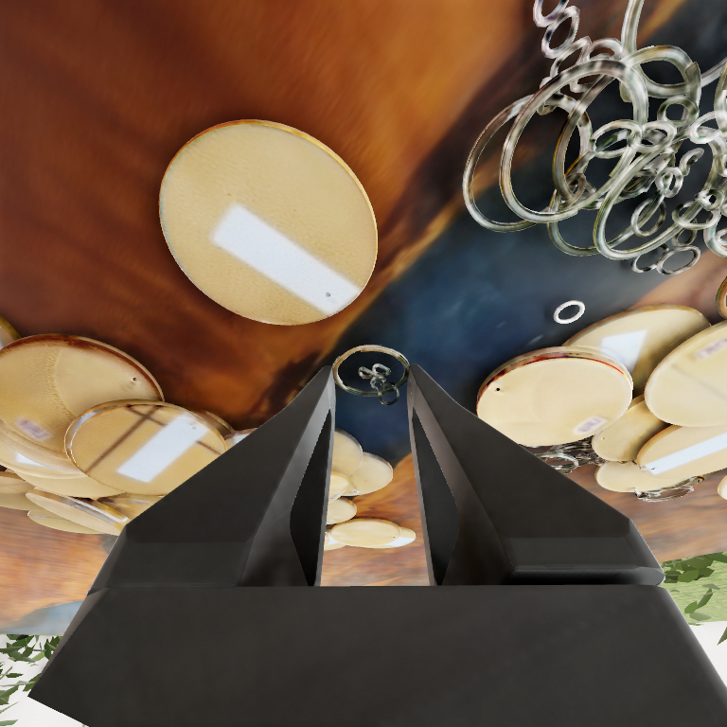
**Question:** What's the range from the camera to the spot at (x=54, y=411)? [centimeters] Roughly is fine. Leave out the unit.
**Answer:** 11

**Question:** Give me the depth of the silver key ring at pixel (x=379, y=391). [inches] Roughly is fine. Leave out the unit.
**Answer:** 5

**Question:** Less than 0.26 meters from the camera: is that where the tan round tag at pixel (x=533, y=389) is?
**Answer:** yes

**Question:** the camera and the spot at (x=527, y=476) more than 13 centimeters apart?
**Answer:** no

